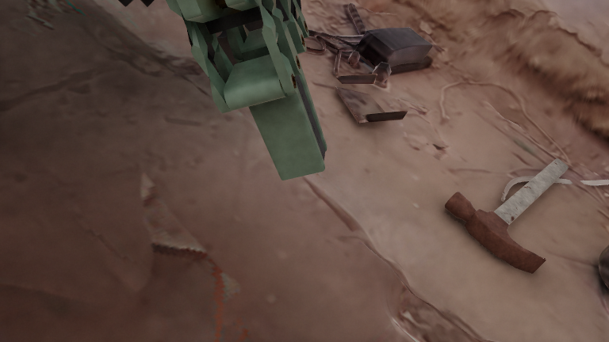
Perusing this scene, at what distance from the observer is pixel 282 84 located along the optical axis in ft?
0.77

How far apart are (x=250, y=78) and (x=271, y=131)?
1.51 inches

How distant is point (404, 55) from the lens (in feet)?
3.06

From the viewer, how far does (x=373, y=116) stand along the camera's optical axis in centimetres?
77.0

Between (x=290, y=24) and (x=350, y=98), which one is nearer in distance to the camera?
(x=290, y=24)

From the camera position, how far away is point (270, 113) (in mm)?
267

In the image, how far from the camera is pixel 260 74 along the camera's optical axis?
241 mm

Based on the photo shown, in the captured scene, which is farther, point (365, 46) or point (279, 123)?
point (365, 46)

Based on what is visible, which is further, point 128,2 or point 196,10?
point 128,2

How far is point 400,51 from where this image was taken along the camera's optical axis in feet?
2.97

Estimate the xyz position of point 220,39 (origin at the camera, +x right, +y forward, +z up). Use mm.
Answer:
(-93, 654, 145)

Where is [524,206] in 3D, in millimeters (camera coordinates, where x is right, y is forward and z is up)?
(277, 750, -44)

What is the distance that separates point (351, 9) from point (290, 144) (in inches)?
32.10

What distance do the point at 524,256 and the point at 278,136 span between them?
0.48m

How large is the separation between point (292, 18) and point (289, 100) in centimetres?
3.9

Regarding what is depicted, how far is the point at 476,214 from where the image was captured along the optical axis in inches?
26.71
